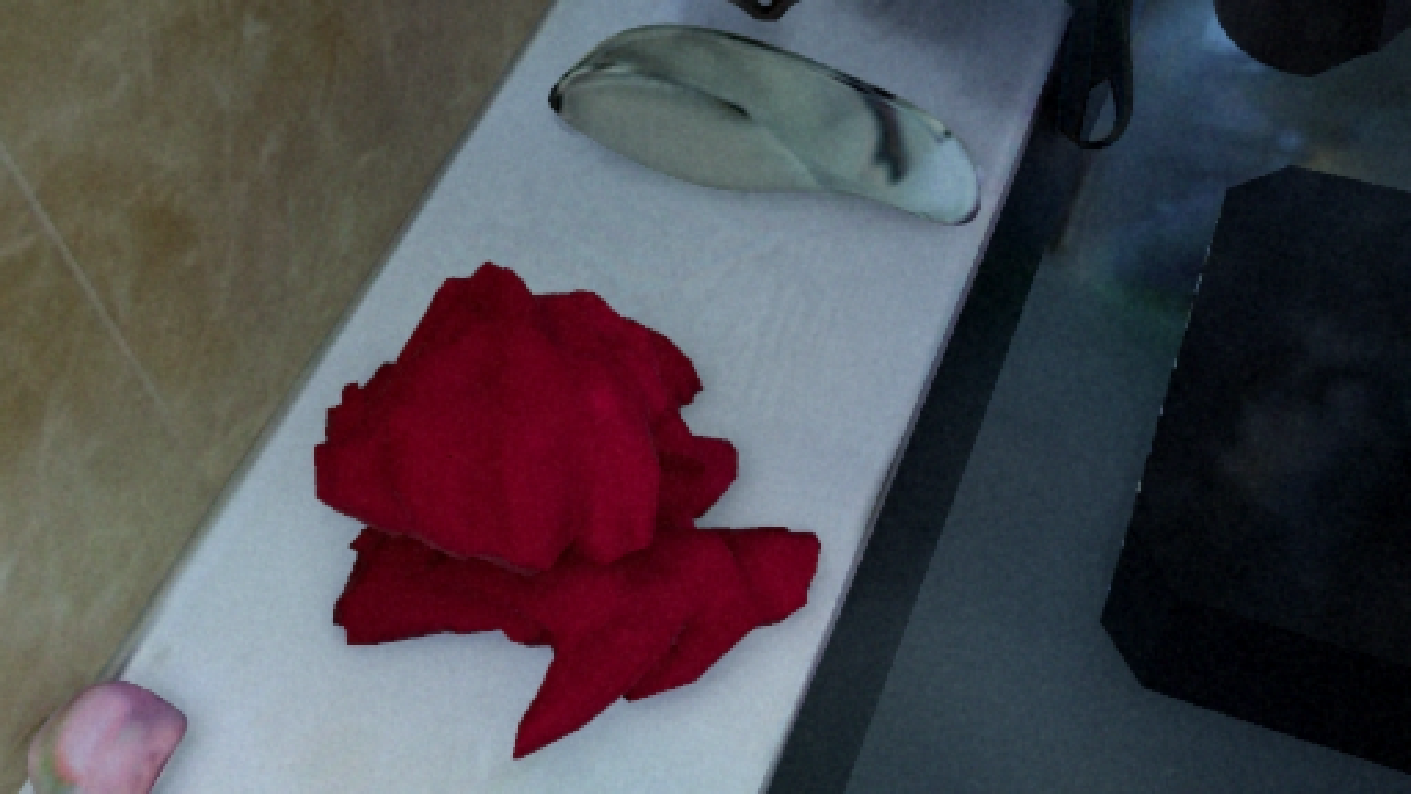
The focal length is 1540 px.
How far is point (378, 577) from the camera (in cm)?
93.2
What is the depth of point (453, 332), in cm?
92.6
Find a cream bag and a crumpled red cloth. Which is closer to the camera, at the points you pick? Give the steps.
Cream bag: pixel (886, 147), depth ≈ 110.6 cm
Crumpled red cloth: pixel (621, 621), depth ≈ 85.8 cm
Compare the depths: 85.8 < 110.6
Answer: crumpled red cloth
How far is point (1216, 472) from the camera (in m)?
1.564
